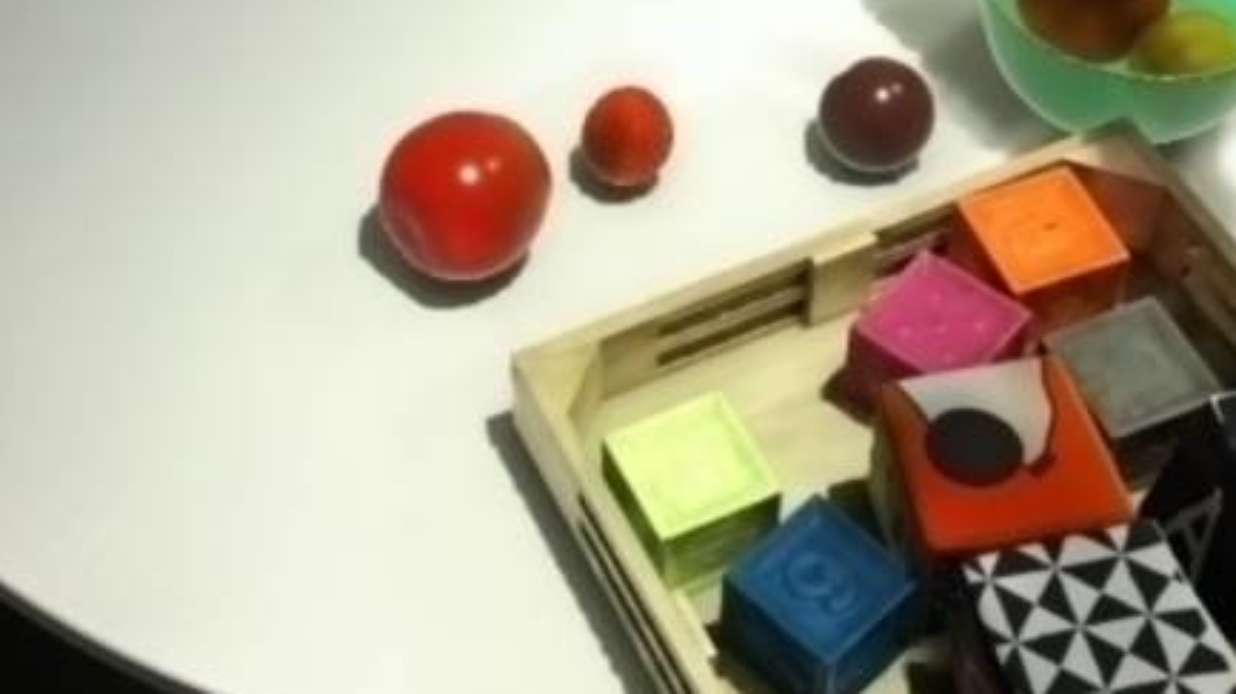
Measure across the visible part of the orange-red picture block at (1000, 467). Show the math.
Real span: about 9.5 cm
Edge pixels: (881, 525), (1094, 422)
Span in pixels = sqrt((1094 - 881)^2 + (525 - 422)^2) = 237 px
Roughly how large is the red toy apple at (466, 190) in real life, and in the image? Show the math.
Real span: about 7.8 cm
Edge pixels: (404, 253), (526, 131)
Span in pixels = sqrt((526 - 404)^2 + (253 - 131)^2) = 173 px
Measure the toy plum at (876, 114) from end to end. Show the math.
Real span: about 5.2 cm
Edge pixels: (836, 155), (917, 74)
Span in pixels = sqrt((917 - 836)^2 + (155 - 74)^2) = 115 px
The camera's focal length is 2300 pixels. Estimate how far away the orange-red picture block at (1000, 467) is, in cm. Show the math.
Depth = focal length * real span / span in pixels = 2300 * 9.5 / 237 = 92.2 cm
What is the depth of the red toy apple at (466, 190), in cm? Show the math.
Depth = focal length * real span / span in pixels = 2300 * 7.8 / 173 = 103.7 cm
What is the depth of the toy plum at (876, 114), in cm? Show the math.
Depth = focal length * real span / span in pixels = 2300 * 5.2 / 115 = 104.0 cm
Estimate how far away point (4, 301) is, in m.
1.070
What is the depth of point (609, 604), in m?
0.939
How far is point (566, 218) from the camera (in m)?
1.073
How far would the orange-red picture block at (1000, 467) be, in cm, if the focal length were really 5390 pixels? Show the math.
Depth = focal length * real span / span in pixels = 5390 * 9.5 / 237 = 216.1 cm
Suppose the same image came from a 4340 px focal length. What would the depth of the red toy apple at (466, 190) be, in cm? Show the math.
Depth = focal length * real span / span in pixels = 4340 * 7.8 / 173 = 195.7 cm
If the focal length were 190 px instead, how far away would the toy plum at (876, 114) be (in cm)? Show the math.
Depth = focal length * real span / span in pixels = 190 * 5.2 / 115 = 8.6 cm
